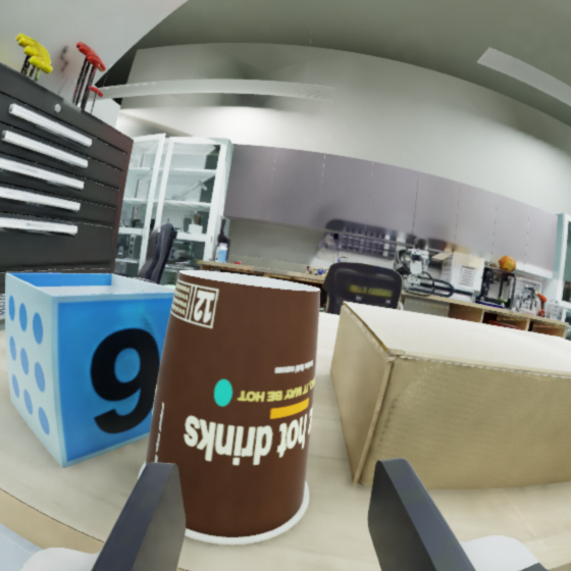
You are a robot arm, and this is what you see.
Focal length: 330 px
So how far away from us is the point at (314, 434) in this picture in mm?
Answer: 224
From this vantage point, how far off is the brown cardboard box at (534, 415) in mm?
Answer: 154
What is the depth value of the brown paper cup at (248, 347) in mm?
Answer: 113
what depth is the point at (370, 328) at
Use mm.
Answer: 214
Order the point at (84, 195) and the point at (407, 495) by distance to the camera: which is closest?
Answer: point at (407, 495)
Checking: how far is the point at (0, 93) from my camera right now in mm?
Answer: 358
